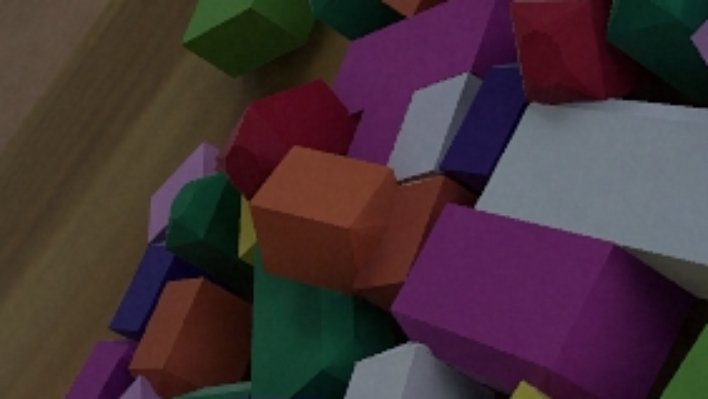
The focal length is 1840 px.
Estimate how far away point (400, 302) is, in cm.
14.4
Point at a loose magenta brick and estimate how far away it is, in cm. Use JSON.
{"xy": [603, 332], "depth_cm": 12.4}
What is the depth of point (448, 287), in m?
0.139
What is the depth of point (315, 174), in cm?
15.5
